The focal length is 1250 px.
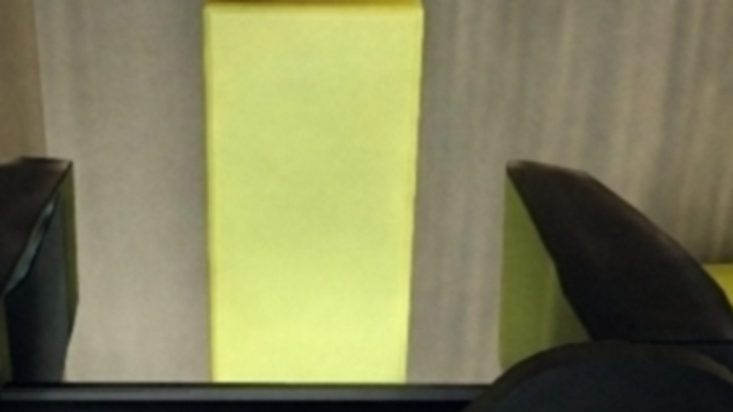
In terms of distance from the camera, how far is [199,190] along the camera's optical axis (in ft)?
0.650

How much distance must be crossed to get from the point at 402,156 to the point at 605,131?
0.045 meters

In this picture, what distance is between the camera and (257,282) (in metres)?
0.174

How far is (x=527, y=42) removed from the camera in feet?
0.624

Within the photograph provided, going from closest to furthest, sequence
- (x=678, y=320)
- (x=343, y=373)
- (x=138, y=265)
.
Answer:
(x=678, y=320)
(x=343, y=373)
(x=138, y=265)

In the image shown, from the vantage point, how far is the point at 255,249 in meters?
0.172

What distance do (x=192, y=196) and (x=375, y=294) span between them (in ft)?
0.130

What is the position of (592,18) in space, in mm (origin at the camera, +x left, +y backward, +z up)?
(-34, -189, 28)

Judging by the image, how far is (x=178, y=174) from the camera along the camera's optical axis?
19.7 centimetres

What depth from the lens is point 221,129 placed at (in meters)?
0.164

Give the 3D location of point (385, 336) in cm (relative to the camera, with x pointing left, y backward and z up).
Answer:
(-0.3, -17.8, -1.8)

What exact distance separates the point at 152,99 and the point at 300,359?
0.047m

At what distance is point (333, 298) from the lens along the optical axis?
17.5 cm

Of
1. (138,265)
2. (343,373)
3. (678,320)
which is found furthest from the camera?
(138,265)

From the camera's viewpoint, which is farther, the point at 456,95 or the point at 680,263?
the point at 456,95

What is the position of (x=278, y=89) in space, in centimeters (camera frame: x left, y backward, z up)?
(1.1, -16.2, 1.5)

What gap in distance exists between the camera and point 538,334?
133 mm

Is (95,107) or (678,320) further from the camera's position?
(95,107)

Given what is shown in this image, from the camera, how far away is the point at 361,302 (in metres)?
0.176

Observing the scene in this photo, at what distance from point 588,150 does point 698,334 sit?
87 mm

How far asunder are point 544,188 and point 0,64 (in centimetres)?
8.9

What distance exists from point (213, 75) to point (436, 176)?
0.051 meters
